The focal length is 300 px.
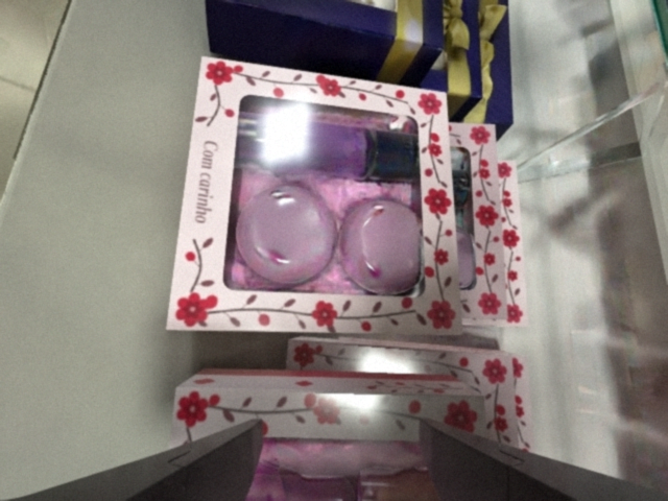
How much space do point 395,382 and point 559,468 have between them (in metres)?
0.122

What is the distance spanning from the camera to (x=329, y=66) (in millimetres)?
240

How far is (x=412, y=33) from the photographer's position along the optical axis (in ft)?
0.700

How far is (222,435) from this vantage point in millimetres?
89

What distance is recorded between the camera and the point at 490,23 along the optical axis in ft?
1.067

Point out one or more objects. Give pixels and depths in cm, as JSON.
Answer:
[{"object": "floral gift box", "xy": [284, 221], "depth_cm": 17.3}]

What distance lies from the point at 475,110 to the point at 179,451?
37.5cm

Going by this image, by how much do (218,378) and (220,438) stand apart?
103 millimetres

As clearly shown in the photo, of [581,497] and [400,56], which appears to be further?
[400,56]

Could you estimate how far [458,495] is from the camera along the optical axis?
8.3cm

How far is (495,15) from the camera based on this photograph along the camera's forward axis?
32.3 cm

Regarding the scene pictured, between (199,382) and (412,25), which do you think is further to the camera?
(412,25)

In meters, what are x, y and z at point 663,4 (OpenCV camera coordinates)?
(0.222, -0.165, 0.200)

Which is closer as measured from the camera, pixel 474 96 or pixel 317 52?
pixel 317 52

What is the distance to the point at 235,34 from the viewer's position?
8.52 inches

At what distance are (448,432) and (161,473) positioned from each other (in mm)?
78

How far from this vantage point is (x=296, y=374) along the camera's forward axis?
192 millimetres

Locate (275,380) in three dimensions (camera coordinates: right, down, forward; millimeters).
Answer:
(-35, 77, 177)
